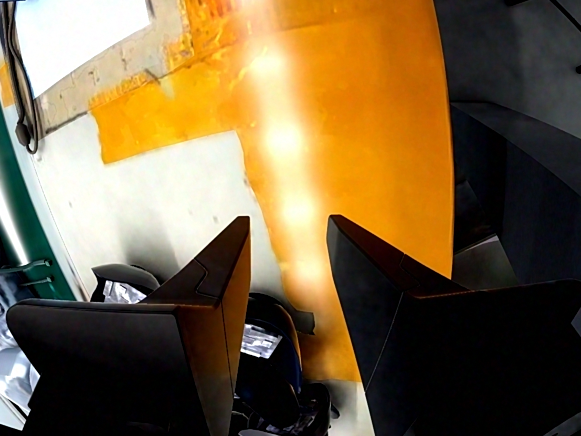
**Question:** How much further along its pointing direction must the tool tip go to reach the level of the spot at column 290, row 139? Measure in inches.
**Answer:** 4.2 in.

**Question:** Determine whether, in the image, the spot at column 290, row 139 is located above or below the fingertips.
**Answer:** Above.

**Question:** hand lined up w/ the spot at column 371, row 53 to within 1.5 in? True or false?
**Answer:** False.

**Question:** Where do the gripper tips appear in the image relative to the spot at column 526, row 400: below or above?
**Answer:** Above.

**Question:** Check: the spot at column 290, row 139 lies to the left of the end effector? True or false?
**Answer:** False.

